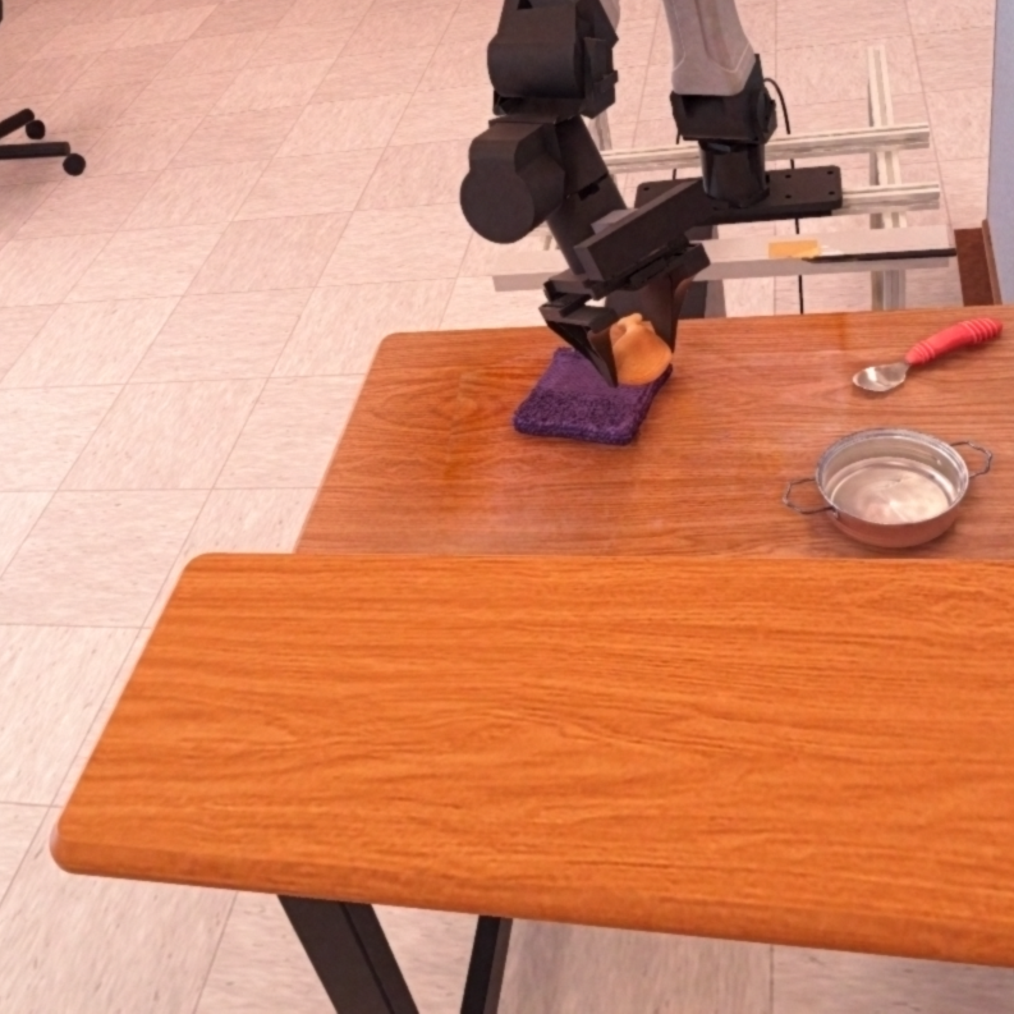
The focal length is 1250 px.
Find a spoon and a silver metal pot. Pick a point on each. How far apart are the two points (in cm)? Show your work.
Spoon: at (954, 336), depth ≈ 99.0 cm
Silver metal pot: at (859, 469), depth ≈ 91.9 cm
Difference across the image ≈ 14.1 cm
Depth difference = 99.0 - 91.9 = 7.1 cm
Total distance = √(difference across the image² + depth difference²) = √(14.1² + 7.1²) = 15.8 cm
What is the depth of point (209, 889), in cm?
148.5
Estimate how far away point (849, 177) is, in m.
2.457
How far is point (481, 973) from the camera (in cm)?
122.8
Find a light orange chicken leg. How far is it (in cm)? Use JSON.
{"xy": [647, 351], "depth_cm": 94.9}
